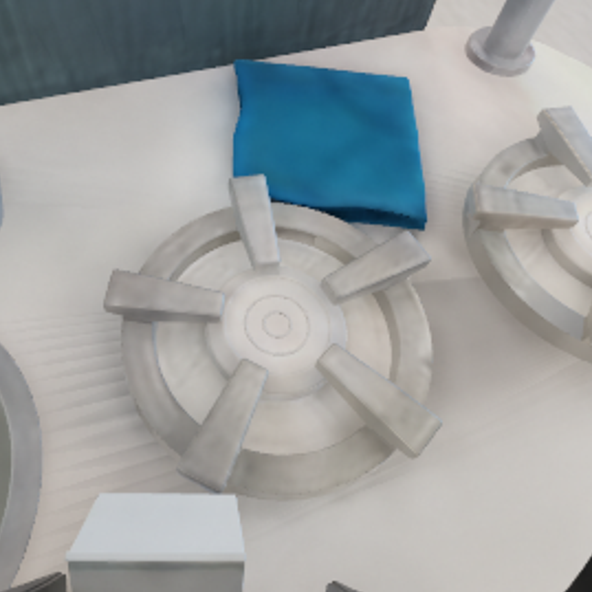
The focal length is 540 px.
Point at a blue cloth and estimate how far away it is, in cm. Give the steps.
Pixel: (287, 117)
Edge pixels: (233, 133), (420, 154)
Size in the image = √((420 − 233)² + (154 − 133)²) = 188 px
Real size ≈ 9.9 cm
Depth = focal length × real size ÷ size in the image = 540 × 9.9 ÷ 188 = 28.4 cm
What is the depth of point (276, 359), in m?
0.216
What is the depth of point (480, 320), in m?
0.243
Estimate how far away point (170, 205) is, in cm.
27.1
